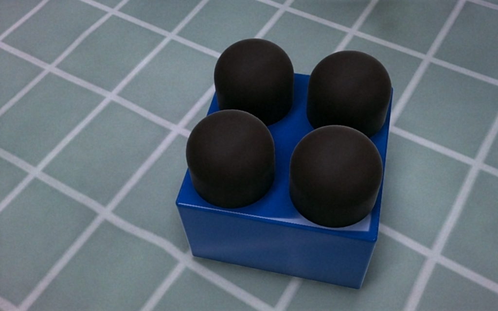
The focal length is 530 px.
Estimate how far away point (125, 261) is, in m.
0.192
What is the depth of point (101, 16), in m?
0.272
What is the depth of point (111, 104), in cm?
23.6
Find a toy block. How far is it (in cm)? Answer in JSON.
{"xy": [321, 188], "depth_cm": 14.2}
